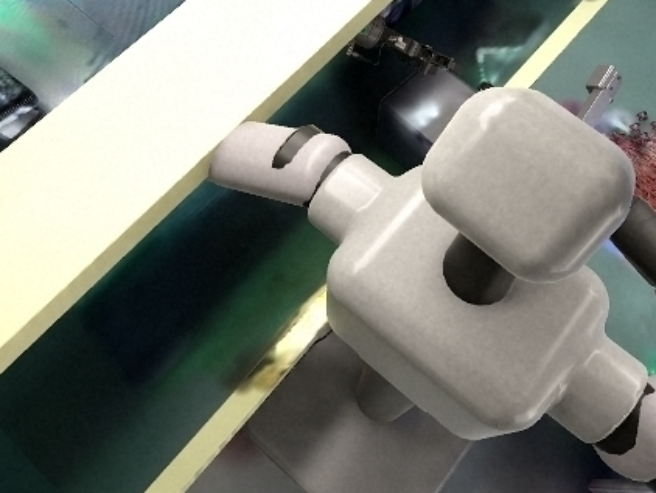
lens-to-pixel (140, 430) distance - 1.09 metres.
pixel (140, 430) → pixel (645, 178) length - 1.07 metres.
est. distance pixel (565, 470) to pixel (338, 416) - 0.69 metres.
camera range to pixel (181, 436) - 1.09 metres.
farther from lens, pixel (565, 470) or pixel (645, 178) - Pixel (565, 470).
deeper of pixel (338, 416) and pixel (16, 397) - Pixel (338, 416).
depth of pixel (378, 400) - 1.22 metres.
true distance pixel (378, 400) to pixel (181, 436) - 0.37 metres.
